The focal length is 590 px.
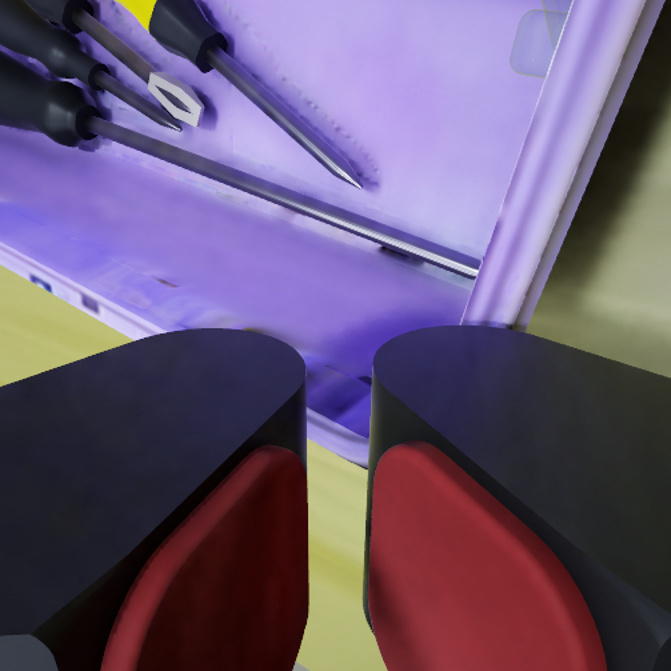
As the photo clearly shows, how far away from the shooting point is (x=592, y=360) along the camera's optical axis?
7.0 centimetres

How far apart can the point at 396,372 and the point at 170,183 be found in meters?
0.156

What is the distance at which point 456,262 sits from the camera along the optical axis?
0.151 metres

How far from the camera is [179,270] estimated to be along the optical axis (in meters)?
0.153

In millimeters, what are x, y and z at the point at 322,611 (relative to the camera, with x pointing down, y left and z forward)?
(121, 6, 252)

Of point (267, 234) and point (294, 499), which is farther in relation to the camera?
point (267, 234)

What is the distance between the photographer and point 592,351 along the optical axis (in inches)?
5.92

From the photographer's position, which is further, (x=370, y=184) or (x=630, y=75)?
(x=370, y=184)

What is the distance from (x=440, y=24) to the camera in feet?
0.459

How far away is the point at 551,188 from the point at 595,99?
0.035 ft

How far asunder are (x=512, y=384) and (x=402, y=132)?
10.5 centimetres

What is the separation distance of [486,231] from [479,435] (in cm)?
10.4

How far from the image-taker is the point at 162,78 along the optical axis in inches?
7.01

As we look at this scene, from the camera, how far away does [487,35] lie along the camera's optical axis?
0.135 m

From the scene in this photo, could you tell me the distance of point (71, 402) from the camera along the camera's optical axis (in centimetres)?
6.0

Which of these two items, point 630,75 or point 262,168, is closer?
point 630,75

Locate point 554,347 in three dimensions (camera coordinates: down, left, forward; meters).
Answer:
(0.002, -0.027, 0.073)

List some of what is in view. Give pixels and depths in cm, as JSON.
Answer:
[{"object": "yellow screwdriver", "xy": [74, 7], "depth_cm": 18.8}]
